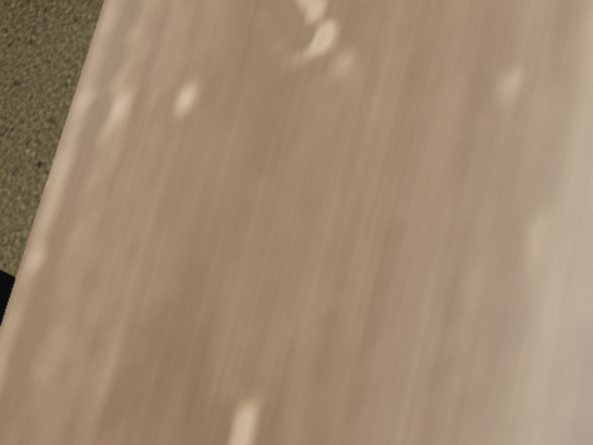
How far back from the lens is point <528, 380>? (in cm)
21
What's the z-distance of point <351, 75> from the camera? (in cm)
25
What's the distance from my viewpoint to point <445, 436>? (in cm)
21
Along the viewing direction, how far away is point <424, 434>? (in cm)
21
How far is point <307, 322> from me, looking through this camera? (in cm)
23
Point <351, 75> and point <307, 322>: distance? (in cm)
5
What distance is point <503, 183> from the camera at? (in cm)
22
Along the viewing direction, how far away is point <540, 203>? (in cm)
22
